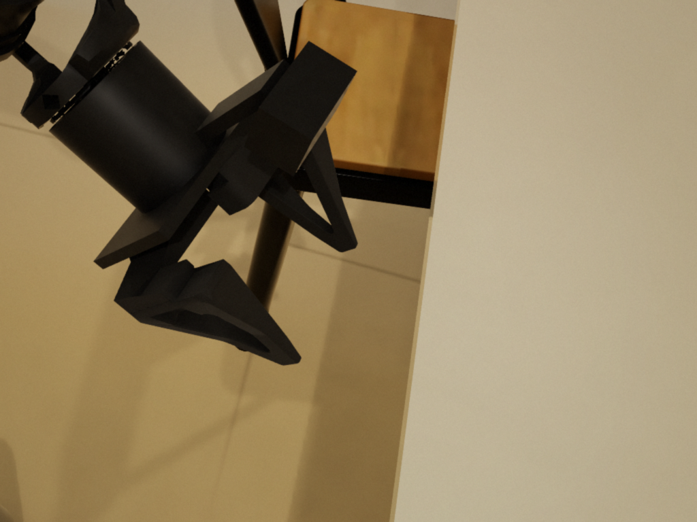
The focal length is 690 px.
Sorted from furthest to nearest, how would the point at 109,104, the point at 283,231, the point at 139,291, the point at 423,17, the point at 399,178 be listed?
the point at 423,17 > the point at 283,231 > the point at 399,178 > the point at 139,291 > the point at 109,104

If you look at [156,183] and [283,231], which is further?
[283,231]

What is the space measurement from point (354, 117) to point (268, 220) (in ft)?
0.596

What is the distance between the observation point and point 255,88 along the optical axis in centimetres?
26.2

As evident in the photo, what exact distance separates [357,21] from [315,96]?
0.774 m

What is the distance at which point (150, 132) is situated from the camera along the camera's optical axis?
294mm

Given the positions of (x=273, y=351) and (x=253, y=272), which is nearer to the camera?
(x=273, y=351)

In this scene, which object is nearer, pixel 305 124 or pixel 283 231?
pixel 305 124

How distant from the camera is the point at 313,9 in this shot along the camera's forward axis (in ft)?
3.208

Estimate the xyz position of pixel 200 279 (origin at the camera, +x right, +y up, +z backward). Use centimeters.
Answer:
(-6.3, -0.8, -29.6)

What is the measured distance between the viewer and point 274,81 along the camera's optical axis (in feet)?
0.851

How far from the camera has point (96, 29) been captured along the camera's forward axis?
272 mm

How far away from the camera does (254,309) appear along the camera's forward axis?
0.311m

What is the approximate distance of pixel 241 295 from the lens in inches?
11.94

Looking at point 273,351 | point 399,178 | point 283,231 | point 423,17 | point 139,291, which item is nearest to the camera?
point 139,291

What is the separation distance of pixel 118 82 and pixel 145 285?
9.2 cm

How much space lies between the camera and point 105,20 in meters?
0.275

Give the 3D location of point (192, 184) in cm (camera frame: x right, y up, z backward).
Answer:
(-6.6, 3.2, -29.4)

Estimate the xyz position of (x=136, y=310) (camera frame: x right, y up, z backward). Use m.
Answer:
(-0.099, -0.023, -0.323)

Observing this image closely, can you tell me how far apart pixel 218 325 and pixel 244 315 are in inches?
1.51

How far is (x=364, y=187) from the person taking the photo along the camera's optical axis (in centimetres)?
86.7

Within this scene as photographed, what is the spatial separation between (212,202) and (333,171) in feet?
0.213

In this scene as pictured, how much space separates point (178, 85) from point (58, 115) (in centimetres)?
5.2
